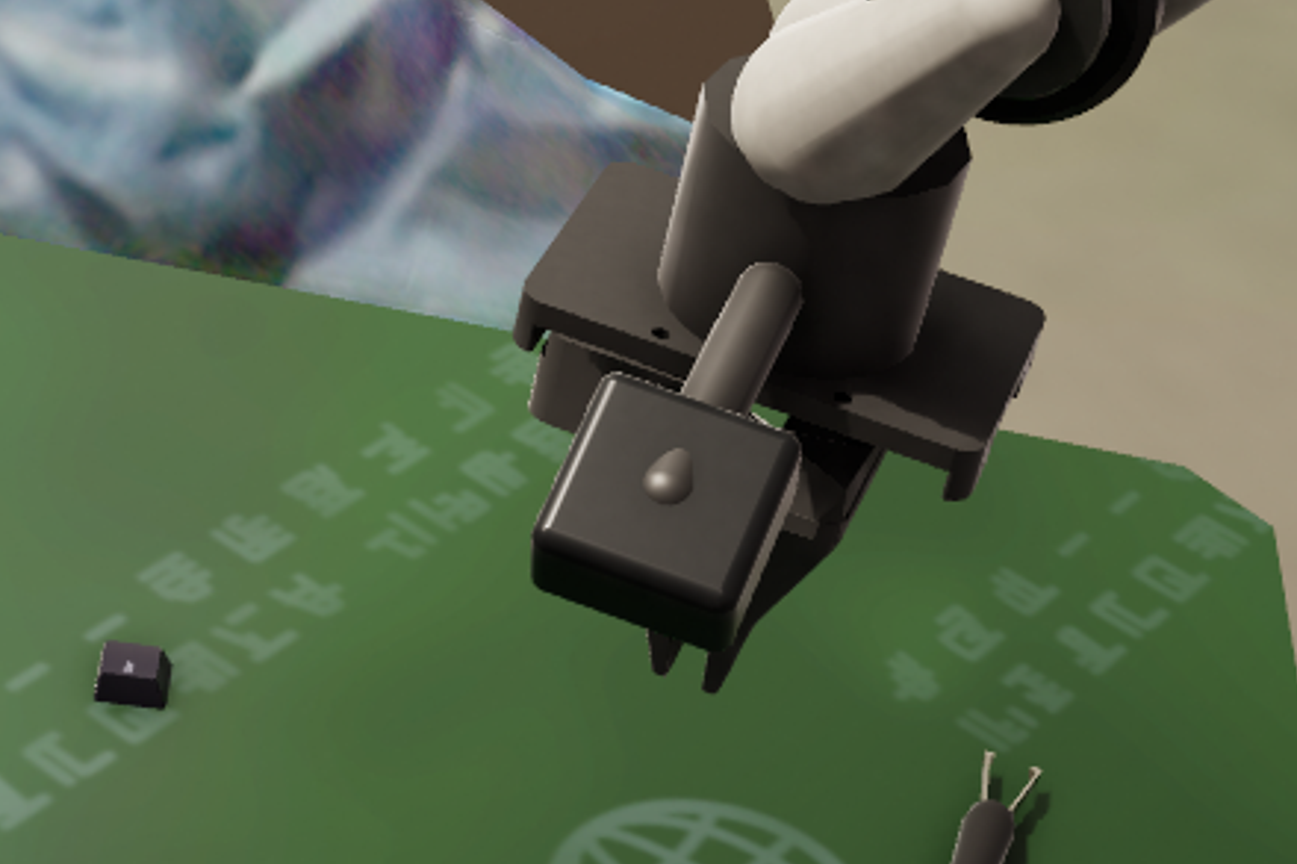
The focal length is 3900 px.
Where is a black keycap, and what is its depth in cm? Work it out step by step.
Location: (145, 682)
Edges: (97, 669), (170, 680)
Size in pixels = √((170 - 97)² + (680 - 669)²) = 74 px
Actual size ≈ 1.9 cm
Depth = focal length × actual size / size in pixels = 3900 × 1.9 / 74 = 100.1 cm
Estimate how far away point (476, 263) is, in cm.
139.6
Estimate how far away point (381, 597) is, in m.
1.048
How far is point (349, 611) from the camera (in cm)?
104.1
